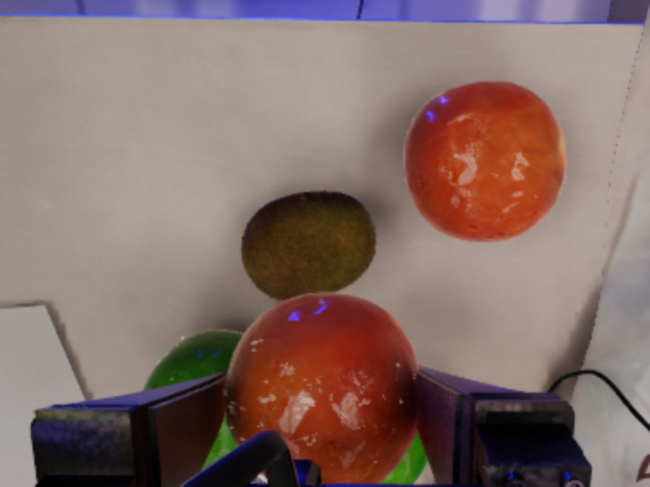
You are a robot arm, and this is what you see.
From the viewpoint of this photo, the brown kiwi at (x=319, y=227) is 247 mm away.
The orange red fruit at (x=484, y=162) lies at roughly 203 mm from the camera.
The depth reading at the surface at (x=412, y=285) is 314 mm.
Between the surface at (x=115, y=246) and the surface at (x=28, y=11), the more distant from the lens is the surface at (x=28, y=11).
